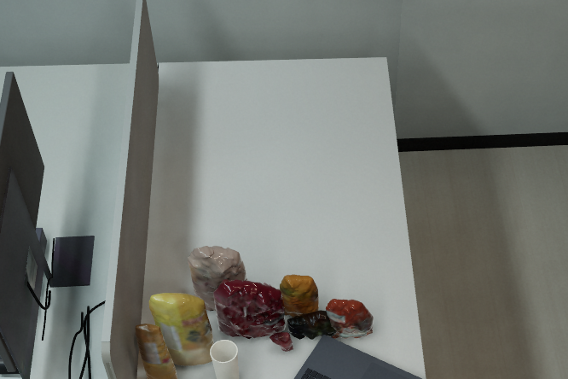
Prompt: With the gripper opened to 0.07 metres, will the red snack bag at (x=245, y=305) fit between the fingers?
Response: No.

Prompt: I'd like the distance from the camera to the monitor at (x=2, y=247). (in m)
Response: Approximately 2.18 metres.

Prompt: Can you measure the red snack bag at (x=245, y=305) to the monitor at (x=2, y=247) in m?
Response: Approximately 0.57 metres.

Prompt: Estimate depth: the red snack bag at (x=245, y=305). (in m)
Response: Approximately 2.43 metres.

